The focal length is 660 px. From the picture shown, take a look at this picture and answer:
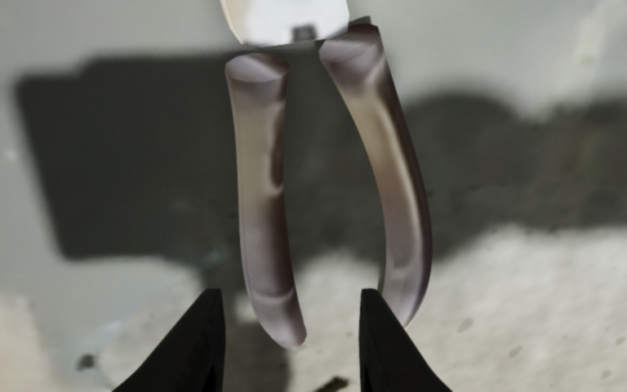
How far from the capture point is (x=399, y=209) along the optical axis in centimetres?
21.2

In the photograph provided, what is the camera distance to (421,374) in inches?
3.78

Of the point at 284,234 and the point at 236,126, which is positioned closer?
the point at 236,126

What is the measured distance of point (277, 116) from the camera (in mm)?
184

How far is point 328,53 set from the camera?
0.597ft

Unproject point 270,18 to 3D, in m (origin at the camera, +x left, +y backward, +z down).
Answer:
(0.011, -0.170, -0.046)

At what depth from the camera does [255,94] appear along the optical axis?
177mm

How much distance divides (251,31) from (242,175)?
0.045 m

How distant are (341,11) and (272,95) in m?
0.029

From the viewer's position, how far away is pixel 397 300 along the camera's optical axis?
0.784ft

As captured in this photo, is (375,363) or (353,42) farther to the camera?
(353,42)

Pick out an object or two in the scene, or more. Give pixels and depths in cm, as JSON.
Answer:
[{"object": "pliers", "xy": [402, 189], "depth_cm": 20.7}]

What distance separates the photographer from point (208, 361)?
11.4cm

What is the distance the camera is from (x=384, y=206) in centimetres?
21.6

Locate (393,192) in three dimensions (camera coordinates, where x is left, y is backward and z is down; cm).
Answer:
(-2.5, -20.8, -0.1)

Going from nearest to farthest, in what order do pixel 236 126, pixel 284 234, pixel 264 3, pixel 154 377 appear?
pixel 154 377
pixel 264 3
pixel 236 126
pixel 284 234

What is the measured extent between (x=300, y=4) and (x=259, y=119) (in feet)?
0.109
